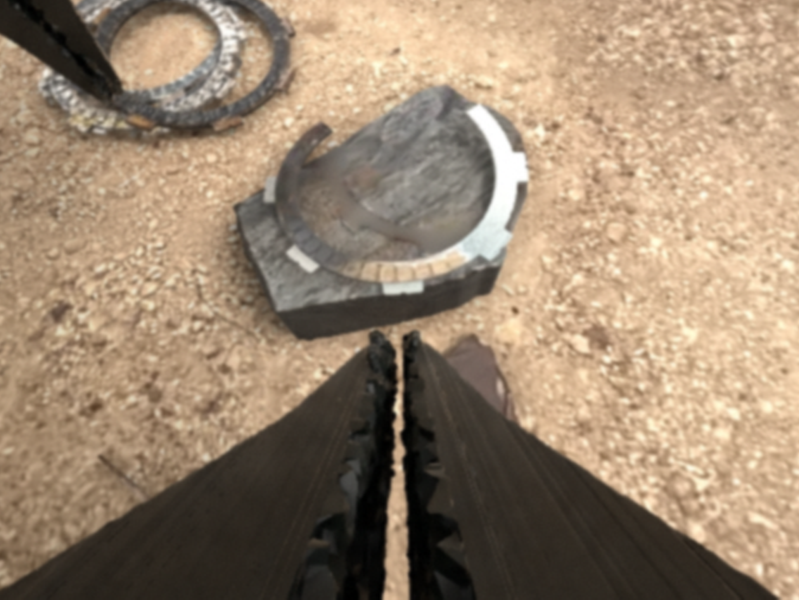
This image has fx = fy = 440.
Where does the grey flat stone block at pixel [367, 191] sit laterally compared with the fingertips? left 0.016 metres
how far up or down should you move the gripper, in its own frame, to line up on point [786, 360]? down 0.067 metres
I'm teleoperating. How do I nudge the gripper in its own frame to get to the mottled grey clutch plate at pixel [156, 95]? left 0.146 metres; up 0.035 metres; forward 0.213 metres
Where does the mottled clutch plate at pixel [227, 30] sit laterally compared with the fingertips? left 0.109 metres
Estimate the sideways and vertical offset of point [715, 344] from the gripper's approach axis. right 0.141 metres; down 0.063 metres
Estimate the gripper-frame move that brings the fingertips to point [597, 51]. right 0.119 metres; up 0.060 metres; forward 0.234 metres
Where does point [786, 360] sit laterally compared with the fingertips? right 0.169 metres
